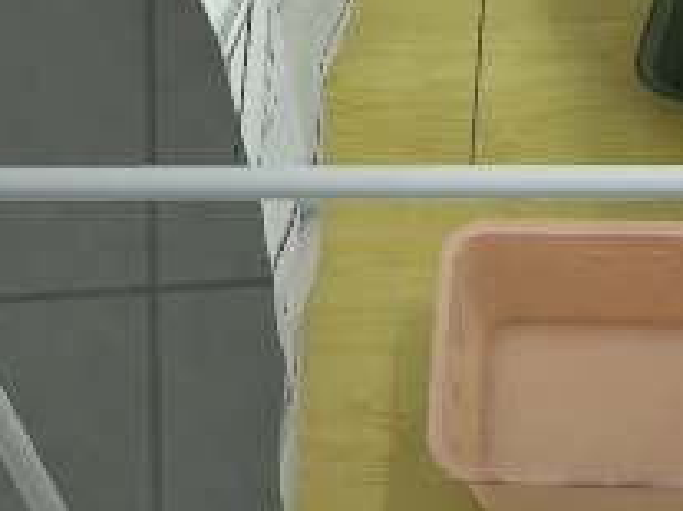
Does the pink storage bin at pixel column 588, row 377 or the point at column 206, row 225 sit farther from the camera?
(A) the point at column 206, row 225
(B) the pink storage bin at pixel column 588, row 377
(A) the point at column 206, row 225

In this picture, how far from the camera is the point at column 186, row 331?
(A) 2.83 m
(B) 4.57 m
(B) 4.57 m

how much further back is the point at column 127, row 209 compared to the point at column 364, row 182
(A) 2.04 m
(B) 1.44 m
(A) 2.04 m

distance from camera to the point at column 555, row 24?
(A) 16.77 m
(B) 8.02 m
(C) 3.83 m
(C) 3.83 m

Are the camera and the point at column 74, row 153 separated by more than 2 m?
(A) Yes
(B) No
(A) Yes

quick q: the point at column 588, row 384 under 2 m from the cam?
(A) Yes
(B) No
(B) No

Checking: how far is the point at column 74, row 153 from the point at column 588, row 384?
(A) 11.34 m
(B) 5.24 m
(C) 1.12 m
(D) 2.42 m
(C) 1.12 m

